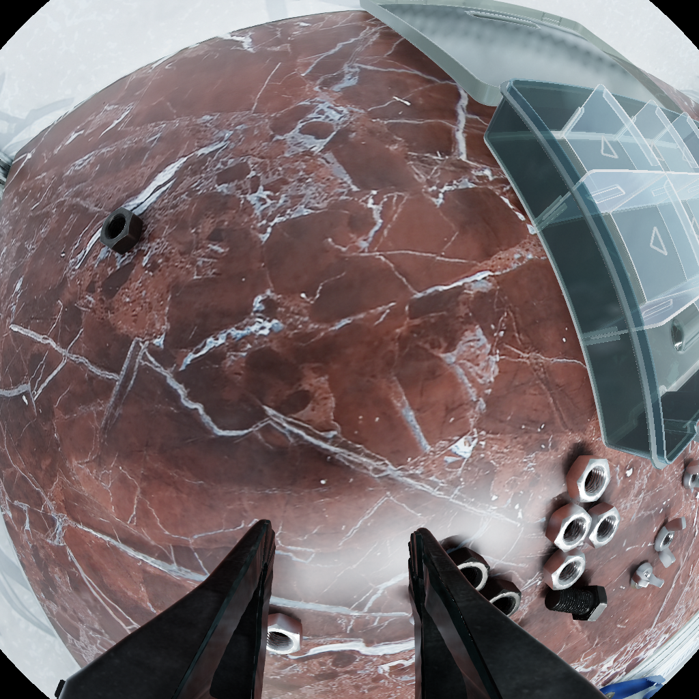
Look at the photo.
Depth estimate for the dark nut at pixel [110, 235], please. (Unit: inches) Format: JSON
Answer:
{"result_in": 5.4}
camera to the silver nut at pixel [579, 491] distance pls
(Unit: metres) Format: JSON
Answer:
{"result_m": 0.119}
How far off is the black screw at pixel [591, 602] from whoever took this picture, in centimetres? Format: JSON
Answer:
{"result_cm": 10.5}
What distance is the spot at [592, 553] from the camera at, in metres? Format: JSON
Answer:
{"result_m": 0.126}
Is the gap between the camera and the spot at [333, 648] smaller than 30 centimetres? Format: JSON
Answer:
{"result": true}
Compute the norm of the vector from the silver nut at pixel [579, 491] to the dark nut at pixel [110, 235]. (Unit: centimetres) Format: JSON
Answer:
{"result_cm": 28.7}
